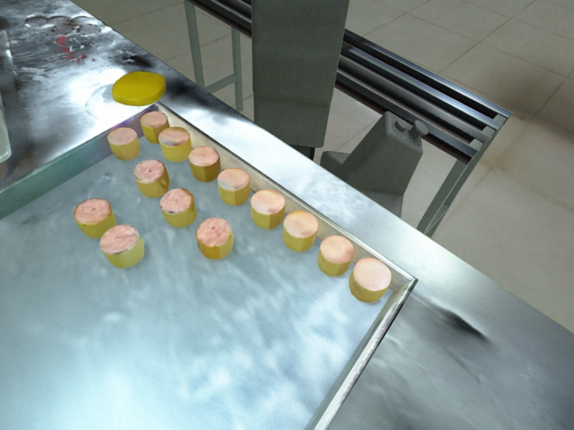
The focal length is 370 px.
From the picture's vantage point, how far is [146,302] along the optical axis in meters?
0.369

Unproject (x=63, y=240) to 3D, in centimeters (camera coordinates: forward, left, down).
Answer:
(40.8, 25.0, 2.9)

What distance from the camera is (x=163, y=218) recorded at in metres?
0.436

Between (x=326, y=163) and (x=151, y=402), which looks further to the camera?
(x=326, y=163)

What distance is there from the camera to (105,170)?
0.478 meters

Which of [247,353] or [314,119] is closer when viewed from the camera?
[247,353]

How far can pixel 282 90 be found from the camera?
2.297 feet

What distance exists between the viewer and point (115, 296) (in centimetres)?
37.1

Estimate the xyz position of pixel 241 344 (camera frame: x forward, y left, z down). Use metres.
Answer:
(0.348, 0.043, 0.123)

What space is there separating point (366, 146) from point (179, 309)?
0.648 meters

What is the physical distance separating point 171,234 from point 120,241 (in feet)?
0.198

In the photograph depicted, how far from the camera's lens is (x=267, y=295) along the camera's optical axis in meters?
0.382

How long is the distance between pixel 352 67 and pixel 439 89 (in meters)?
0.269

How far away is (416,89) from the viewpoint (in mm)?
1073

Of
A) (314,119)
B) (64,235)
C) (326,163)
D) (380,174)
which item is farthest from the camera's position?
(326,163)

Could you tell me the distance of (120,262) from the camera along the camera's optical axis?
0.379 m

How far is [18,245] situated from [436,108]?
0.993 m
